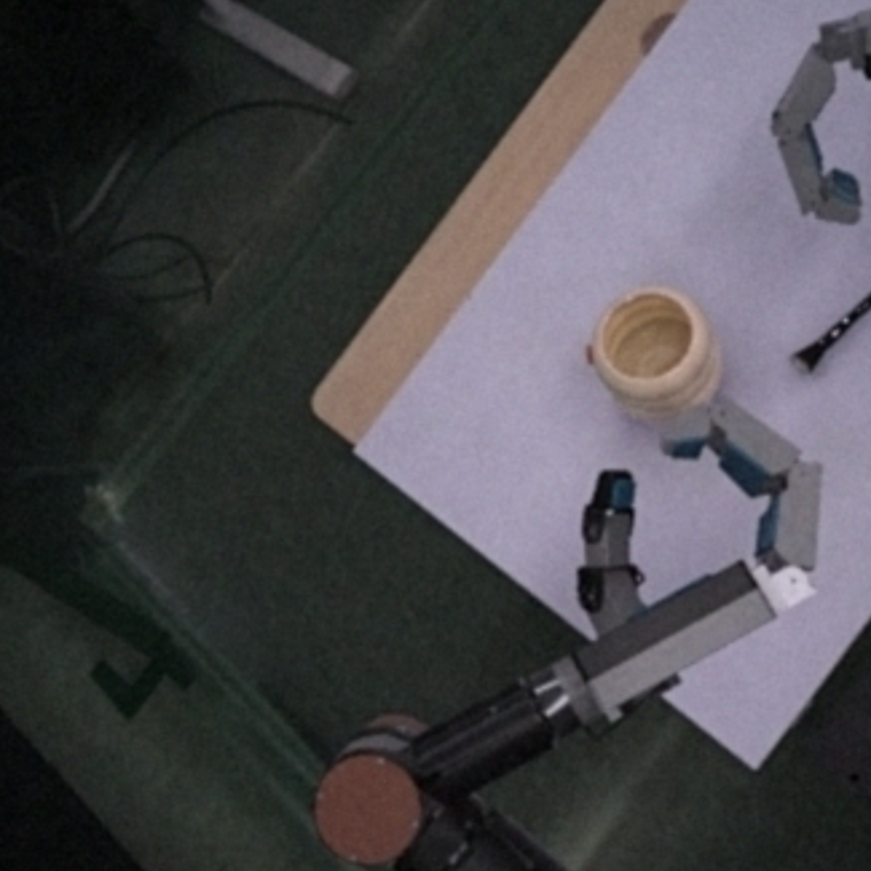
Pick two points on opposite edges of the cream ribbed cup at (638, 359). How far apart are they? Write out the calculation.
True size ≈ 10.5 cm
Endpoints: (597, 376), (712, 329)
Size in pixels = √((712 - 597)² + (376 - 329)²) = 124 px
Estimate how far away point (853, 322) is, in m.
0.929
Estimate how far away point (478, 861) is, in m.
0.647
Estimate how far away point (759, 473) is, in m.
0.609
